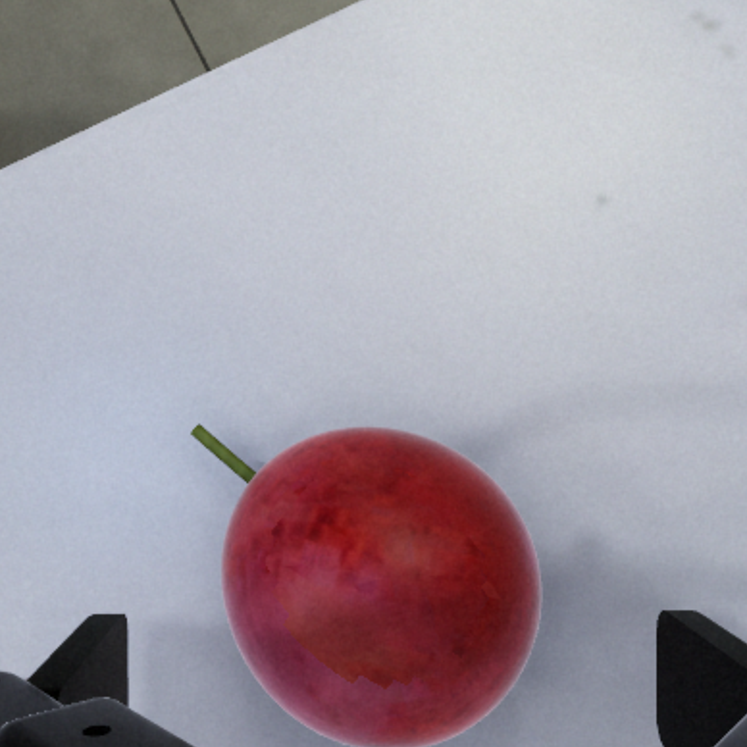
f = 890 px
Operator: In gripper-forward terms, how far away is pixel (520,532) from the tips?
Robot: 0.01 meters
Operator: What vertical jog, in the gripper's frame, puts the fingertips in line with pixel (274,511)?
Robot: 0.02 meters up
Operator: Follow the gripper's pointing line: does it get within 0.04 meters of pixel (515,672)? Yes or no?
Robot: yes
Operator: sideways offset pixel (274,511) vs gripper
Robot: 0.02 meters left
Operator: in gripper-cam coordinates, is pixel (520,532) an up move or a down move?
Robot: up
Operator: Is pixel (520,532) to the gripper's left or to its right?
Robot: right
